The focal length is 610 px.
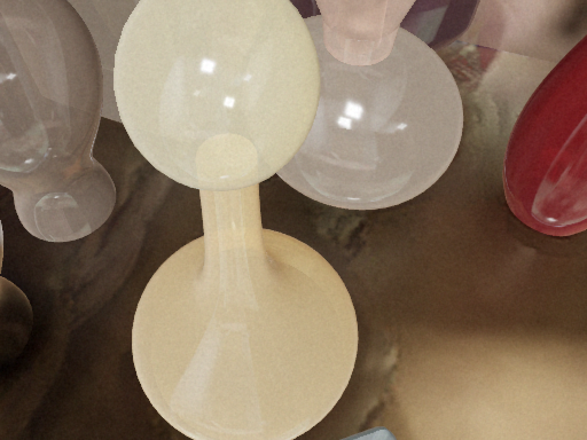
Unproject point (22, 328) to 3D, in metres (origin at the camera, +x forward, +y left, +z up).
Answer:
(0.207, 0.092, -0.037)

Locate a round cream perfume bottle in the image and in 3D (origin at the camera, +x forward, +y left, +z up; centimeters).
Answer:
(266,336), at (17.1, 0.8, -3.3)

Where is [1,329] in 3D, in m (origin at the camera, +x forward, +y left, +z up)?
(0.198, 0.095, -0.036)

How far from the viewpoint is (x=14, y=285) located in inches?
8.43

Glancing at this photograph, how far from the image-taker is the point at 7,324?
200 mm

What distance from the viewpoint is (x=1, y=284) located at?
0.203 m

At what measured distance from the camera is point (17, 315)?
0.205 meters

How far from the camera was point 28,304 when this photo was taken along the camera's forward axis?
214 mm

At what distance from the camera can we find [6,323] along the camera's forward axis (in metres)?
0.199

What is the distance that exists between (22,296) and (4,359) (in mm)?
23

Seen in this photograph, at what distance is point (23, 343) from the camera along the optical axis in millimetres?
208

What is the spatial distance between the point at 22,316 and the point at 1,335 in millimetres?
11

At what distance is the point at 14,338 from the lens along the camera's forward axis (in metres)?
0.203
